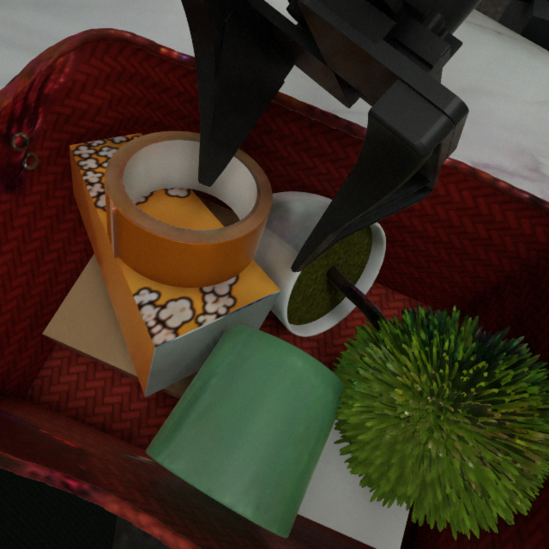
Operator: Camera distance of the green cup at (268, 427)? Answer in millimeters.
Robot: I'd estimate 204 mm.
Operator: Out of the green spiky potted plant at (429, 401) and the spot at pixel (292, 314), which one is the farther away?
Robot: The spot at pixel (292, 314) is further away.
Operator: What's the camera's distance to the orange tape roll at (242, 180)? Answer in millimeters.
Robot: Roughly 281 mm.
